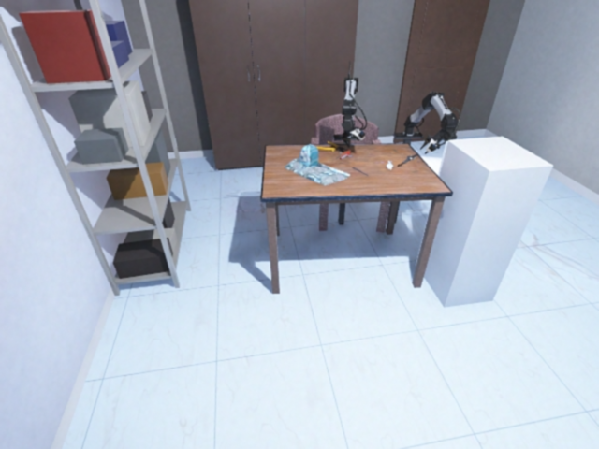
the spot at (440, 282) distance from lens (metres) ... 2.30
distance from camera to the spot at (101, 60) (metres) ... 1.66
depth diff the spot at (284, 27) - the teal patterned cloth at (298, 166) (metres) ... 0.99
